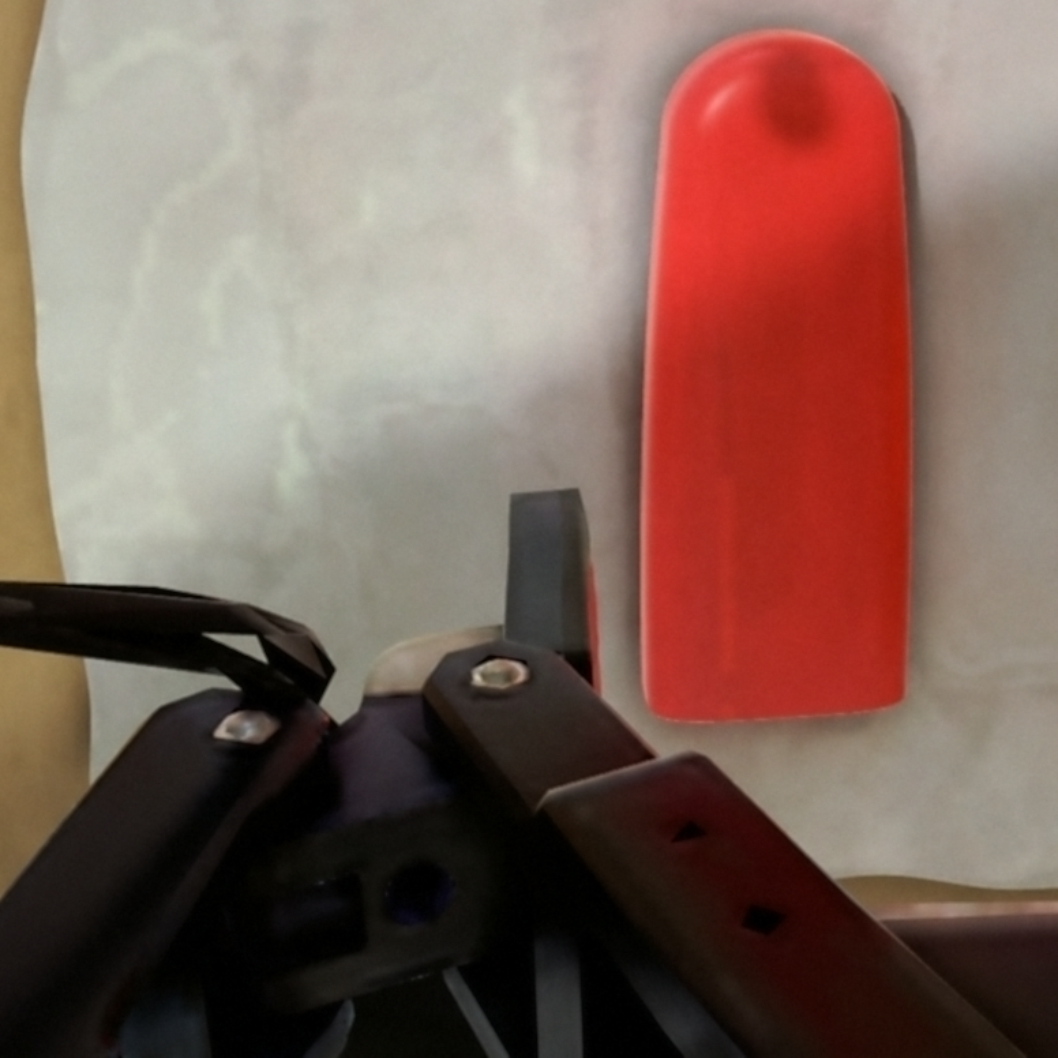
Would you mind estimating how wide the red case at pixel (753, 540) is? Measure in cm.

4.0

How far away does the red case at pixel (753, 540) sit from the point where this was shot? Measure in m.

0.238

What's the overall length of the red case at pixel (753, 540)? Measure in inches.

4.2

